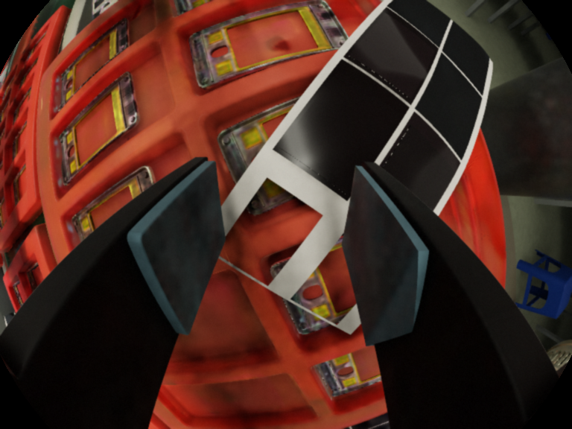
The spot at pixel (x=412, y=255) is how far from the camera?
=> approx. 1.1 inches
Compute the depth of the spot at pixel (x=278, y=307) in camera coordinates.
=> approx. 4.2 inches
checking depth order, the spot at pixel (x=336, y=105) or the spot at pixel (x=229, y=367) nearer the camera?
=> the spot at pixel (x=336, y=105)
